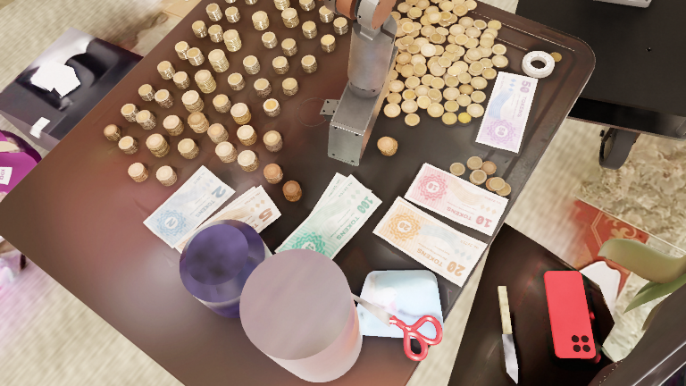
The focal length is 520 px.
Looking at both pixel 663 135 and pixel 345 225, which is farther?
pixel 663 135

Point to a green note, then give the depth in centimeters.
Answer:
(326, 222), 77.9 centimeters

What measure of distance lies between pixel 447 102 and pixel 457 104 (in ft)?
0.05

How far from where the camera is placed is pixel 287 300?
1.765ft

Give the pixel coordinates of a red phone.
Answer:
[581, 342]

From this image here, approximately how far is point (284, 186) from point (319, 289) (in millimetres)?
286

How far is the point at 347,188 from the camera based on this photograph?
80.0 cm

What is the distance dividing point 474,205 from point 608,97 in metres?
0.68

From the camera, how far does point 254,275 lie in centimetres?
55.4

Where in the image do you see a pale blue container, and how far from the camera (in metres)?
(378, 308), 0.688 metres

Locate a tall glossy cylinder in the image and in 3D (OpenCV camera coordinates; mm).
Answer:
(310, 331), at (-33, 138, 521)

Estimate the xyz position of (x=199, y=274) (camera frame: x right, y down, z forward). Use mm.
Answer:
(-175, 100, 637)

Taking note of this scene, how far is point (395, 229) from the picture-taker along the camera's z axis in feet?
2.50

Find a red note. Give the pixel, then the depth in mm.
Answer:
(446, 192), 779 mm

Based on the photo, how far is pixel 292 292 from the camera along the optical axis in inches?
21.30

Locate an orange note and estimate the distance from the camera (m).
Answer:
(400, 228), 0.761 m

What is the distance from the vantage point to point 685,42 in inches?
50.32

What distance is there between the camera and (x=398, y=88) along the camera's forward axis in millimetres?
876

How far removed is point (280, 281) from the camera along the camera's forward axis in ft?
1.80

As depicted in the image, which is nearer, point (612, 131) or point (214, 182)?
point (214, 182)

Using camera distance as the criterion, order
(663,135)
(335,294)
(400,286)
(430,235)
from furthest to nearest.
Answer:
(663,135)
(430,235)
(400,286)
(335,294)

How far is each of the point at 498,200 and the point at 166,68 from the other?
0.61 metres

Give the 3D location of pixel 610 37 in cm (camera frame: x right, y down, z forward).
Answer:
(67.0, -38.8, 130.9)
